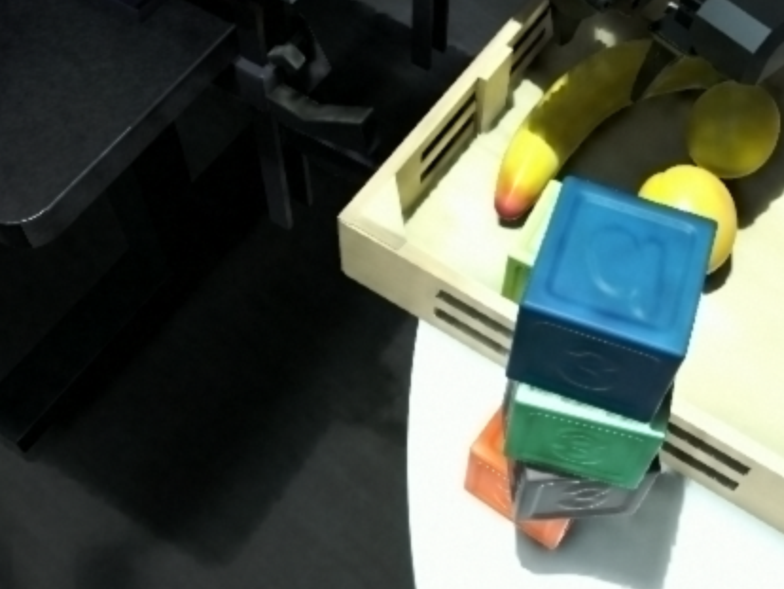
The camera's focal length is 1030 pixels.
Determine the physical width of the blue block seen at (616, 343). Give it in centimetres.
5.2 centimetres.
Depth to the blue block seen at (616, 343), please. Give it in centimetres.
31.2 centimetres.
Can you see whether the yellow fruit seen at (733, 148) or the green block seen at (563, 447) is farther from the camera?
The yellow fruit.
